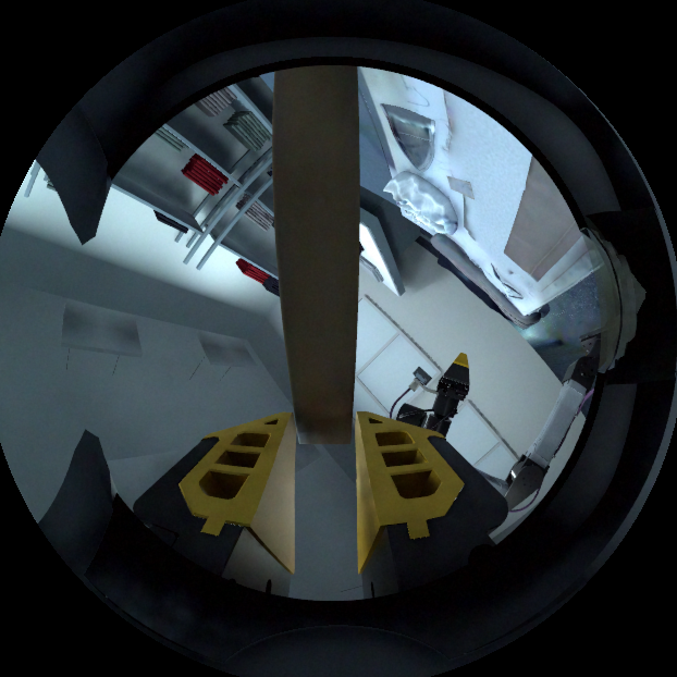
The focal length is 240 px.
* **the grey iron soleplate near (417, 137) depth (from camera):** 40.8 cm
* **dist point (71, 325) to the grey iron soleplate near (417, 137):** 191.7 cm
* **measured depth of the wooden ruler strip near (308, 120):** 4.6 cm
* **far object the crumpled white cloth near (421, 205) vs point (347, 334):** the crumpled white cloth near (421, 205)
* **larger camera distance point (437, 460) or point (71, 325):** point (71, 325)
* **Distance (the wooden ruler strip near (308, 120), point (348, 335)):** 6.6 cm
